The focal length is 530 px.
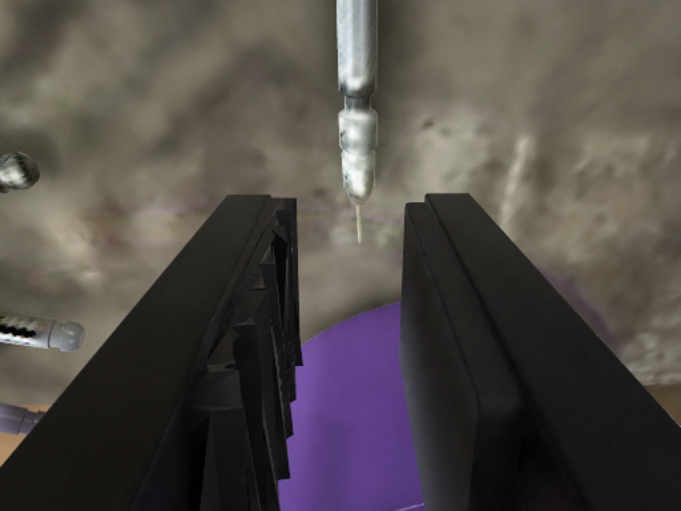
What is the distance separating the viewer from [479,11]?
10.5 centimetres

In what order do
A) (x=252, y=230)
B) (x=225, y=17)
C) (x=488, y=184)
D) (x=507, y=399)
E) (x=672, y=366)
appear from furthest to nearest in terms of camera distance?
1. (x=672, y=366)
2. (x=488, y=184)
3. (x=225, y=17)
4. (x=252, y=230)
5. (x=507, y=399)

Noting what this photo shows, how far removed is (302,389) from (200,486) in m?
0.095

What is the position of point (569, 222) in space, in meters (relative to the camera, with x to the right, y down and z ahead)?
(0.059, -0.008, 0.136)

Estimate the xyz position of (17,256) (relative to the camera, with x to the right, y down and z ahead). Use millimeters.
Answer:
(-79, 0, 129)

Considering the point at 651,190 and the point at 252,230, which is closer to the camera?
the point at 252,230

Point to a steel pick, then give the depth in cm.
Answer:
(350, 69), 10.0 cm

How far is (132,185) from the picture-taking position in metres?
0.121

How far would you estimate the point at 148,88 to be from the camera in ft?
0.356

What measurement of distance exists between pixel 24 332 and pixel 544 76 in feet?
0.437

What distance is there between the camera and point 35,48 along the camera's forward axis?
0.102 metres

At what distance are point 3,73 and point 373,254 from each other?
0.090 metres

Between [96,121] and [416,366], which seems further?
[96,121]

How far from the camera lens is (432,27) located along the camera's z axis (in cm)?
10.6

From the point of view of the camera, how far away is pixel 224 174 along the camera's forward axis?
0.121m

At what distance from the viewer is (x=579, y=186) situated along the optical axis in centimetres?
13.0

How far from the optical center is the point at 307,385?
0.130m

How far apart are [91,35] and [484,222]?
8.5 centimetres
